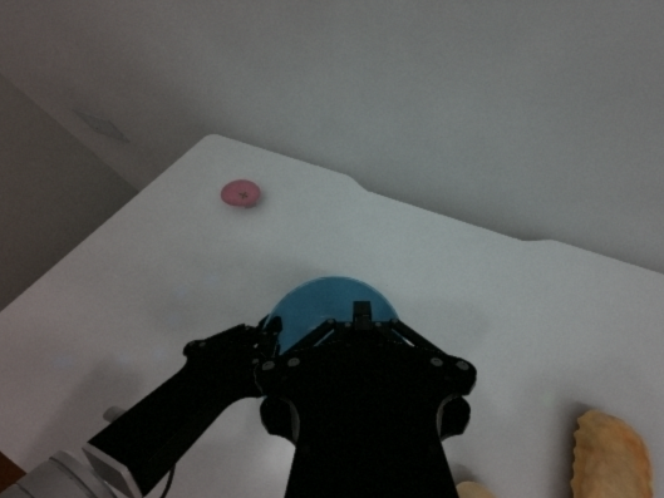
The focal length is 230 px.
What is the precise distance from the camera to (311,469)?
0.204ft

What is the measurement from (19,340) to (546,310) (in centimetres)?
80.5

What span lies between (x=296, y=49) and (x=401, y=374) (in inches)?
17.83

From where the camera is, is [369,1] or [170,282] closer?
[369,1]

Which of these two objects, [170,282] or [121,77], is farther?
[121,77]

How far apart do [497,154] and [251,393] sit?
43.7 centimetres

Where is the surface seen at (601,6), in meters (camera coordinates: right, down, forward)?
(0.251, -0.223, 0.187)

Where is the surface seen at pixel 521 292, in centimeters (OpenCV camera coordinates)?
(31.5, 7.3, 34.8)

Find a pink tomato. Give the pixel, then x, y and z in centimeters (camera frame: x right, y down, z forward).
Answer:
[246,197], at (-15.3, -9.6, 46.5)

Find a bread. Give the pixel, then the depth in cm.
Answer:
(624,459), 21.9 cm

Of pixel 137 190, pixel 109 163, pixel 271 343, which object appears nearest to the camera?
pixel 271 343

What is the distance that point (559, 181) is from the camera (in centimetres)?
31.8

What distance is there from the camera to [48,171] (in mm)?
1154

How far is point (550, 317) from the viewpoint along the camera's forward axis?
0.324 meters

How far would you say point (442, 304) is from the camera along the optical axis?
1.164ft

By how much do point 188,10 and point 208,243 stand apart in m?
0.376

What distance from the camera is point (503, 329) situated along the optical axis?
325mm

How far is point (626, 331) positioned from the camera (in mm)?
301

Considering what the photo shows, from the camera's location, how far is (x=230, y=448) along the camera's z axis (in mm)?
304
